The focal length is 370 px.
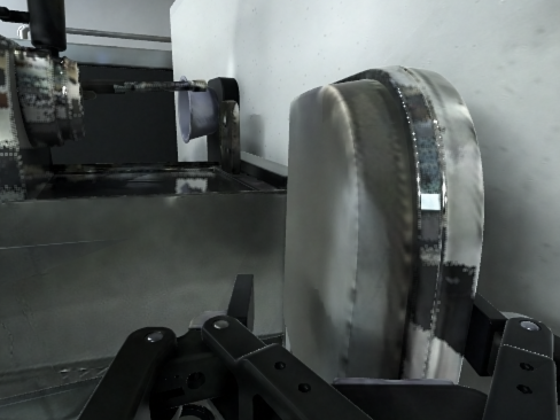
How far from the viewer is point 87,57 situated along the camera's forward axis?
0.827 meters

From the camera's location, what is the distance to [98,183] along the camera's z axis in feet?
1.099

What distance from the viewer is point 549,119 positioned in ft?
0.493

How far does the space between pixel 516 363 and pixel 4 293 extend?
0.281 metres

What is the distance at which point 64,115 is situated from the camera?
262 mm

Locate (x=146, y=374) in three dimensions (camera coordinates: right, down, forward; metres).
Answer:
(-0.033, 0.040, 0.088)

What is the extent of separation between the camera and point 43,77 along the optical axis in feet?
0.813

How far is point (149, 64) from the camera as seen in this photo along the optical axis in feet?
2.898

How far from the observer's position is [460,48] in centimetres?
18.4

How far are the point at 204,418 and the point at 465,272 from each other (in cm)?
36.1

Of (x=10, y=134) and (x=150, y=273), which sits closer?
(x=10, y=134)

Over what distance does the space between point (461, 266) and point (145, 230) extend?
0.700ft

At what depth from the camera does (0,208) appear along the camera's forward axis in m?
0.226

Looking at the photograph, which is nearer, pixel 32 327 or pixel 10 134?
pixel 10 134

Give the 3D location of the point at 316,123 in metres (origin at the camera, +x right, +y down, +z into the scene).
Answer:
(0.016, -0.039, 0.168)
